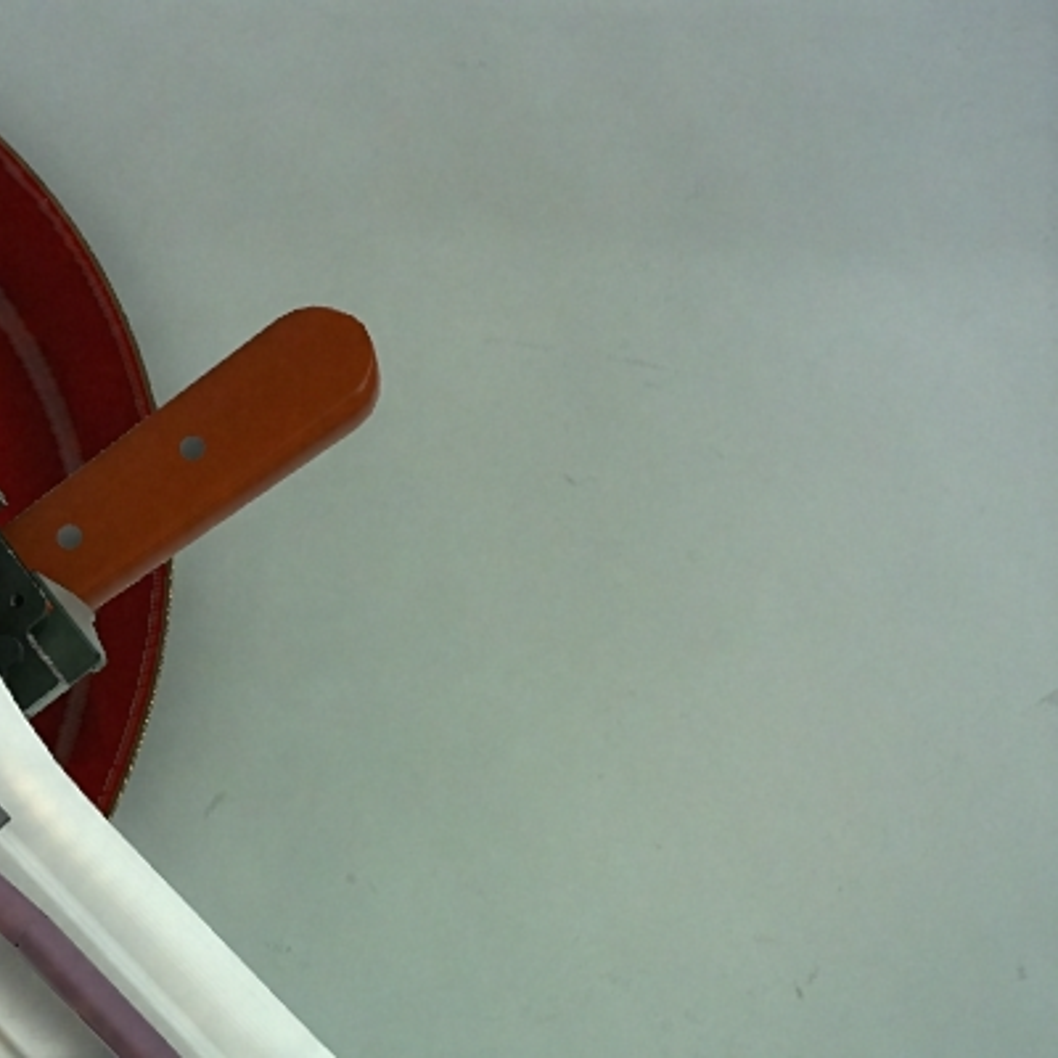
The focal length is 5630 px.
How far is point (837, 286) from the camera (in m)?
1.283
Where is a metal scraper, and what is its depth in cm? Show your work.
Position in the image: (93, 519)
Edges: (163, 404), (240, 507)
Span in pixels = √((240 − 163)² + (507 − 404)²) = 129 px
Physical span ≈ 2.6 cm
Distance = focal length × physical span / span in pixels = 5630 × 2.6 / 129 = 113.5 cm
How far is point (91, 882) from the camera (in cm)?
80.5
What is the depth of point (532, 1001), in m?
1.233
